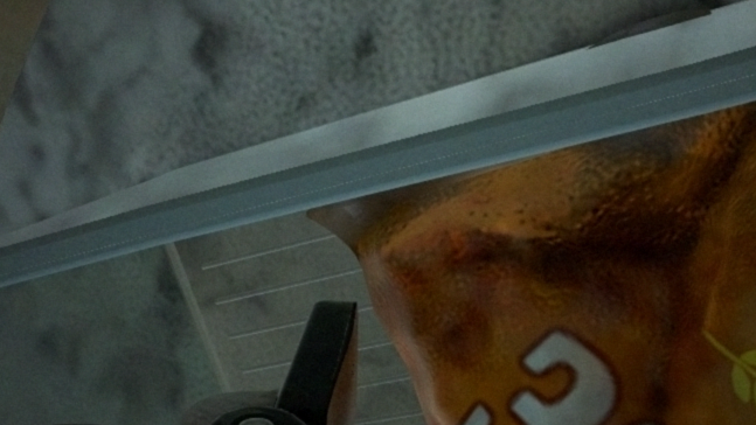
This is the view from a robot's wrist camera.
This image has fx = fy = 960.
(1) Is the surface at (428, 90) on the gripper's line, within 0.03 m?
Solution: no
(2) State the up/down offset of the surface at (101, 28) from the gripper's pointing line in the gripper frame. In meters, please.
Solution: 0.042 up
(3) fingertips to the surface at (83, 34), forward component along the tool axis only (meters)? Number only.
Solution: 0.090
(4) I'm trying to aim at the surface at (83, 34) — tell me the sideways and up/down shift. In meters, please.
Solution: 0.121 left, 0.040 up
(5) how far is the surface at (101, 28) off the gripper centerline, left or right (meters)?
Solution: 0.116 left
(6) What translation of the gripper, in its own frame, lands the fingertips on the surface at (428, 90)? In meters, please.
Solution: 0.033 left, 0.031 up, 0.063 forward
